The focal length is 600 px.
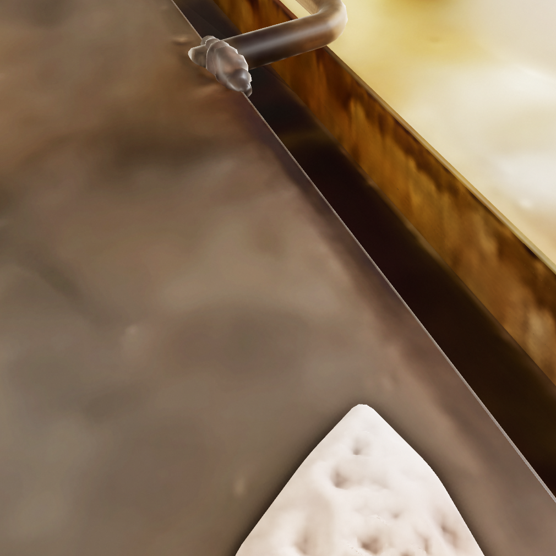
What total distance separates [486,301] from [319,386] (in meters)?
0.11

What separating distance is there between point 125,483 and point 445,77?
0.21m

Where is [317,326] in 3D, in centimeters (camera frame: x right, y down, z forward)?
(0.9, 1.1, 13.9)

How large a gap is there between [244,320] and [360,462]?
0.154ft

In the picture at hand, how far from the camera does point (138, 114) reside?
196 millimetres

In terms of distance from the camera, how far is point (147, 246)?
15.7 cm

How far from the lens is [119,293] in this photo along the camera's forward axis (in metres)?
0.15

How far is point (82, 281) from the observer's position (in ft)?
0.49

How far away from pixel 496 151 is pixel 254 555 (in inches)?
6.73

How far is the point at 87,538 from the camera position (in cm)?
10.9

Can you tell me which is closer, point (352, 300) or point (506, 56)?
point (352, 300)

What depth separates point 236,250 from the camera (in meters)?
0.15

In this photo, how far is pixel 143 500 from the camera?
0.11m

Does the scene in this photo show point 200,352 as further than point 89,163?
No

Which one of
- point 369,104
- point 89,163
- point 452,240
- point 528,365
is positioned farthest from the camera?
point 369,104

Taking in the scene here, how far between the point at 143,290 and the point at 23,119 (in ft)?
0.29

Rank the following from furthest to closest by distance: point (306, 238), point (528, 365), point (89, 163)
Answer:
point (528, 365) → point (89, 163) → point (306, 238)

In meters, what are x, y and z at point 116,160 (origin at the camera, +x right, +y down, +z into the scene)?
(-0.048, -0.035, 0.181)

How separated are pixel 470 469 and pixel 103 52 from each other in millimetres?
190

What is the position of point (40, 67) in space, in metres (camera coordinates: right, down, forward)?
(-0.084, -0.075, 0.216)

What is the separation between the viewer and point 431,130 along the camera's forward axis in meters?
0.23

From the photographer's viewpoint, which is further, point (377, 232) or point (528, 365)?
point (377, 232)

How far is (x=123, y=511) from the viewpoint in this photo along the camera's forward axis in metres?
0.11
